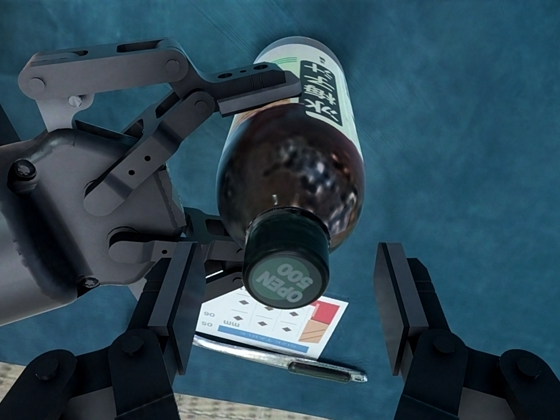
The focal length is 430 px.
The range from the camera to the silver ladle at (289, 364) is 46.5 cm.
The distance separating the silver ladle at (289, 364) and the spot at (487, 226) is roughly 24.9 cm.
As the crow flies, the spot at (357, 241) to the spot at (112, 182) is 24.7 cm.
